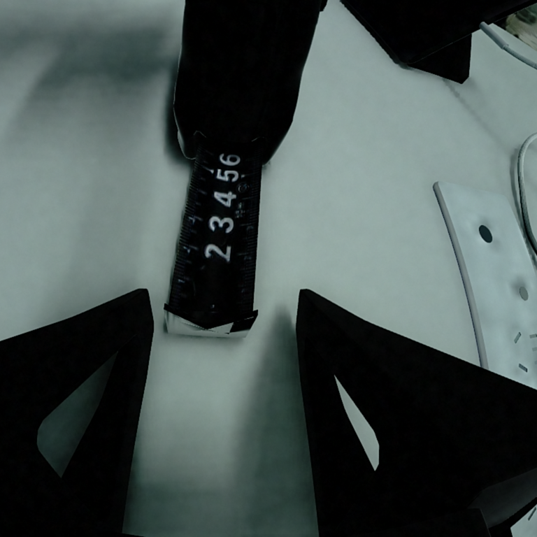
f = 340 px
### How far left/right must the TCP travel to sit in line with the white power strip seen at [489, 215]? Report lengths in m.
Right: 0.132 m.

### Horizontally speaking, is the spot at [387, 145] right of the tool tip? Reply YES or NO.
YES.

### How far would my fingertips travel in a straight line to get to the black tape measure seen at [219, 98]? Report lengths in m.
Approx. 0.064 m.

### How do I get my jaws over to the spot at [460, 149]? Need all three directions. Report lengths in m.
Right: 0.135 m; up: 0.038 m; forward: 0.100 m.

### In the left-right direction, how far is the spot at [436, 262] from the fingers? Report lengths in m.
Right: 0.087 m.

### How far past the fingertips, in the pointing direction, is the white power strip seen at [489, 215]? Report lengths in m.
Approx. 0.058 m.

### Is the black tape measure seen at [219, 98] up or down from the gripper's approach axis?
Up.

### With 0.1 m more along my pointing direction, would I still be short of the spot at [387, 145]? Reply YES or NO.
NO.

